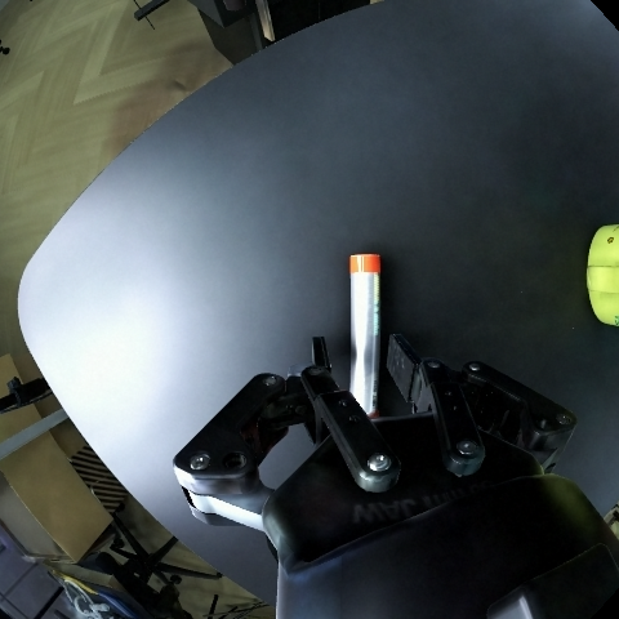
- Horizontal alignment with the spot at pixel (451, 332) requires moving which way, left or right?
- Right
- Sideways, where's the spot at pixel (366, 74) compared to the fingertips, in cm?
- Right by 1.2 cm
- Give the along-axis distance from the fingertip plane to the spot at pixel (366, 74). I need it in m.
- 0.040 m
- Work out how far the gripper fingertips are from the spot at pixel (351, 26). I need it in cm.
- 23.1 cm
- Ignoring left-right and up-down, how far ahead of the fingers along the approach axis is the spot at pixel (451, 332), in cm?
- 0.6 cm
